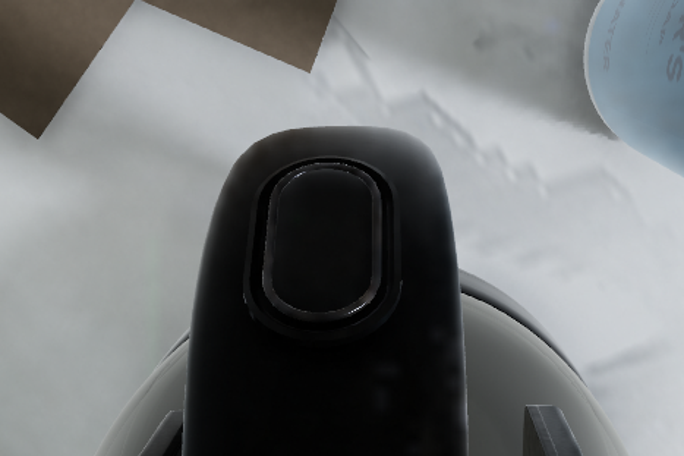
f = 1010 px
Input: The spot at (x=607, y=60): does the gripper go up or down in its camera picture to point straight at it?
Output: Up.
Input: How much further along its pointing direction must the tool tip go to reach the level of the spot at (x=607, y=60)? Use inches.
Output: Approx. 4.2 inches.
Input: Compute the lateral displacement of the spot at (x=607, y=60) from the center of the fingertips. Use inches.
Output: Right 2.4 inches.
